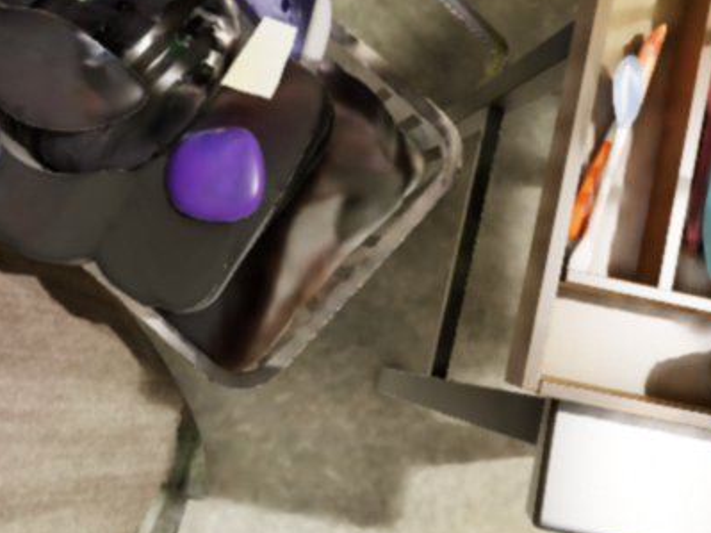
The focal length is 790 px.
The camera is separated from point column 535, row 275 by 479 mm.
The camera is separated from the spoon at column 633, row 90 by 489 mm.
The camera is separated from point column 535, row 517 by 490 mm.
